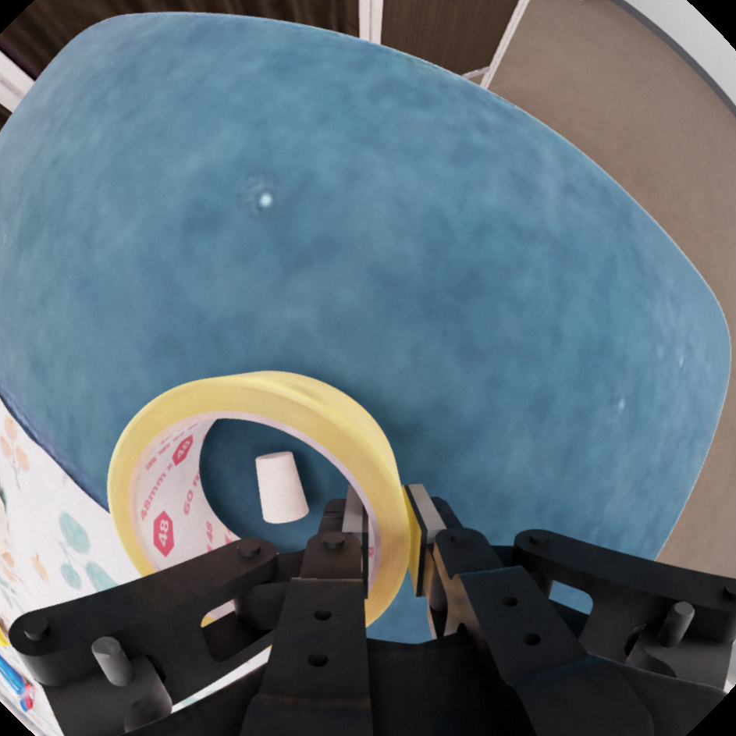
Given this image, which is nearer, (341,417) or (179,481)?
(341,417)

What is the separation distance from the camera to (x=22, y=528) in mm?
138

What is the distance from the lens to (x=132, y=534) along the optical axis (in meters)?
0.083

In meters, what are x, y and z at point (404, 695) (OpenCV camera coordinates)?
(0.005, 0.041, 0.028)

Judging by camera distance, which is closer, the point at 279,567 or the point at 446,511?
the point at 279,567

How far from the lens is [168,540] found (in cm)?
9.8

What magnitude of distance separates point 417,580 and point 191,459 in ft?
0.332

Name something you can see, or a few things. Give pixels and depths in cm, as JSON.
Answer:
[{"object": "yellow tape roll", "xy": [344, 433], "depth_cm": 8.2}, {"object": "small white stopper", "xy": [279, 474], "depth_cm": 12.8}]

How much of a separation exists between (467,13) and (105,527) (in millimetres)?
1021

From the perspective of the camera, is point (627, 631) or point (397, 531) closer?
point (627, 631)

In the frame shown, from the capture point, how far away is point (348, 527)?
0.079m

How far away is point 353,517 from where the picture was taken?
3.33 inches

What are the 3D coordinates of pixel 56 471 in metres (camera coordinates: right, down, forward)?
(-0.194, 0.065, 0.140)

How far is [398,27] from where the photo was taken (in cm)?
41.4

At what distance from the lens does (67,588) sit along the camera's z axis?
0.140 m

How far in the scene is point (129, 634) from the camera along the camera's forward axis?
0.103 ft

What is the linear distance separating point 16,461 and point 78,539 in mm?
75

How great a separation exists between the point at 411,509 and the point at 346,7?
69.6 cm
